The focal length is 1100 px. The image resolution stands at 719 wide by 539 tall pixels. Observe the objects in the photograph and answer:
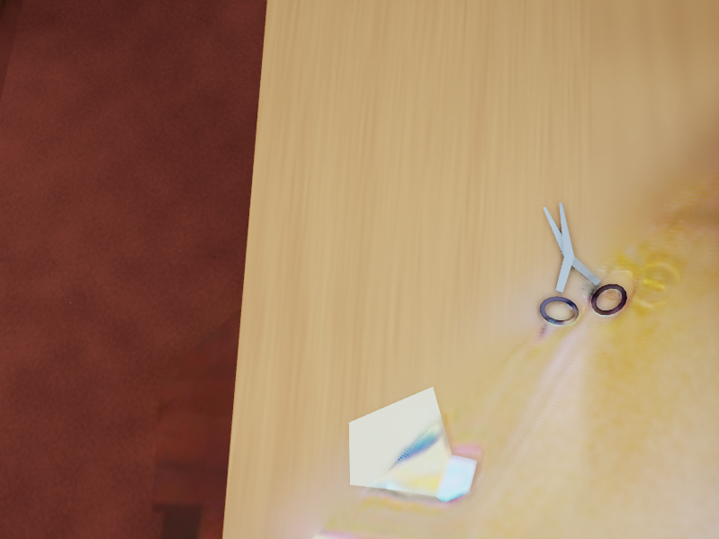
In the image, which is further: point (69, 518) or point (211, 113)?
point (211, 113)

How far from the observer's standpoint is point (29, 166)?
246.4 centimetres

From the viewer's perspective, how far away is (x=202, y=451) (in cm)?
218.6

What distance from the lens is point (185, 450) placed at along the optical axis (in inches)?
86.16

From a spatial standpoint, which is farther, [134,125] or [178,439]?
[134,125]

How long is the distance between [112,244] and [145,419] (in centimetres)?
40.5

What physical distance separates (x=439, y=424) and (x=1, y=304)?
4.082ft

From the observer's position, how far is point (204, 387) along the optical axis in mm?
2238

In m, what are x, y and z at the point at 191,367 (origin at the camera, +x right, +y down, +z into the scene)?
(-0.346, 0.202, 2.256)

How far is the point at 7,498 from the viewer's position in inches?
85.50

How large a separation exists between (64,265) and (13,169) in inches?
10.79

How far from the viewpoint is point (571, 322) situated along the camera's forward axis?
4.901 feet

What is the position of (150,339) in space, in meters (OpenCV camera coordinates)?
(-0.434, 0.146, 2.286)

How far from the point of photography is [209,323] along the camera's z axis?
2292 mm

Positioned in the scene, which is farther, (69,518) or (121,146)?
(121,146)

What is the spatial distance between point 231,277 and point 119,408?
1.173 feet

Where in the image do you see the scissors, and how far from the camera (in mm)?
(565, 238), 1544 mm

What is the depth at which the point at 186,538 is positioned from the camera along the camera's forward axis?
211.9cm
